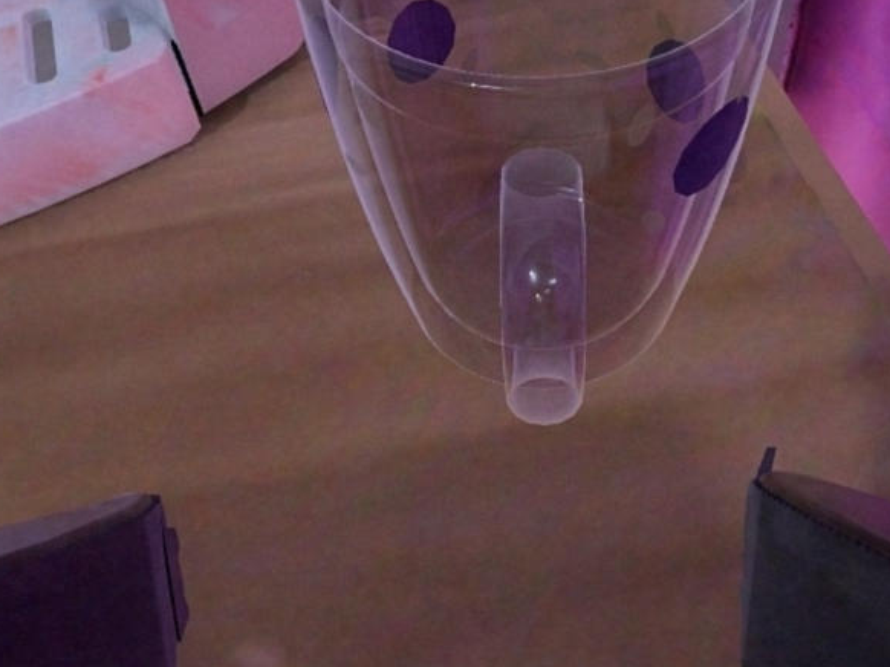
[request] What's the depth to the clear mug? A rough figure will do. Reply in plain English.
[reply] Its depth is about 0.18 m.
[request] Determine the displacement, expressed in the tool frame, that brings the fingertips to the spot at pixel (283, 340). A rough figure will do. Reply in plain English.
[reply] It's 0.05 m left, 0.03 m down and 0.12 m forward in the gripper's frame.
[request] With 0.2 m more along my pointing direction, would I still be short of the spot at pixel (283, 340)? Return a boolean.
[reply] False
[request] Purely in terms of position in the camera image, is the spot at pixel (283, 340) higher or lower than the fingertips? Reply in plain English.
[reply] The spot at pixel (283, 340) is higher in the camera image.
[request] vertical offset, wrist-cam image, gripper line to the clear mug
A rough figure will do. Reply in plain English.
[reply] Target offset 0.04 m up.
